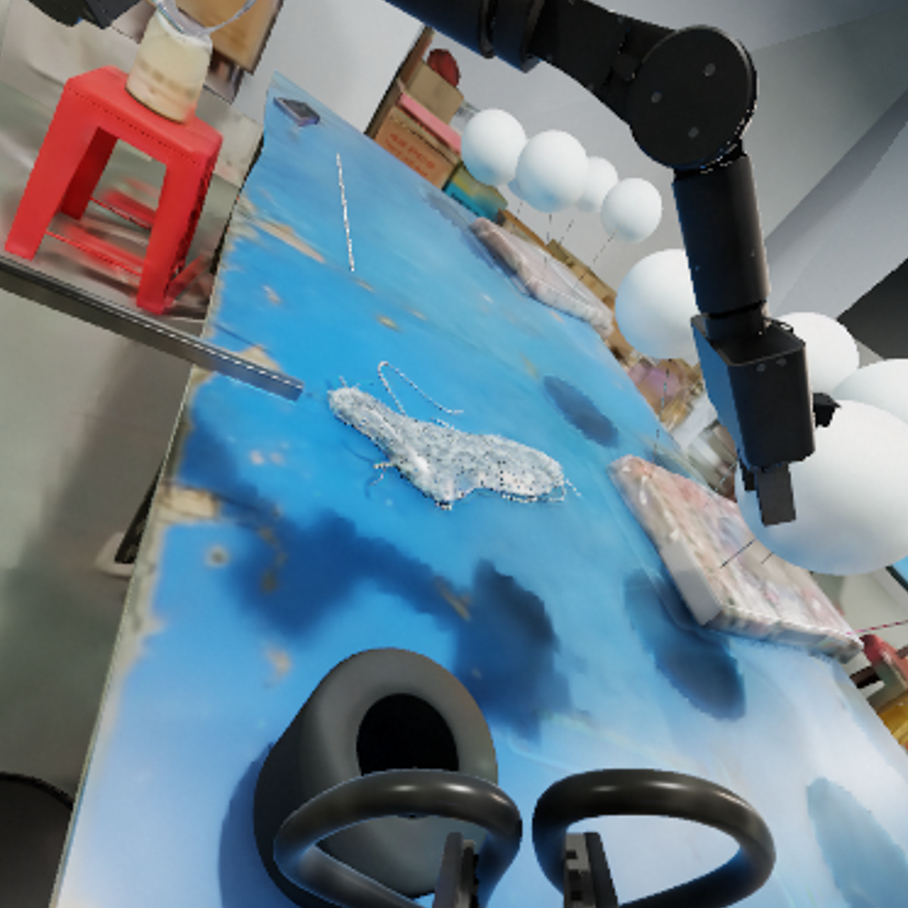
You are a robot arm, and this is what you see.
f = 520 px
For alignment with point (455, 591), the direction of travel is left.
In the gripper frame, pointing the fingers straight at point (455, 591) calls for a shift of 55 millimeters left and 95 millimeters down.
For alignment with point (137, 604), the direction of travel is left.
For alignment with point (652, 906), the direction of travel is right.
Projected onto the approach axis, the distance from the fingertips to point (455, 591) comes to 383 millimeters.
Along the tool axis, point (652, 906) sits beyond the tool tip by 19 millimeters.
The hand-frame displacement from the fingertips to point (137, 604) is 223 millimeters left, 28 millimeters down and 202 millimeters forward.
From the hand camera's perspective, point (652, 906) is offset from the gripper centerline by 25 millimeters down.
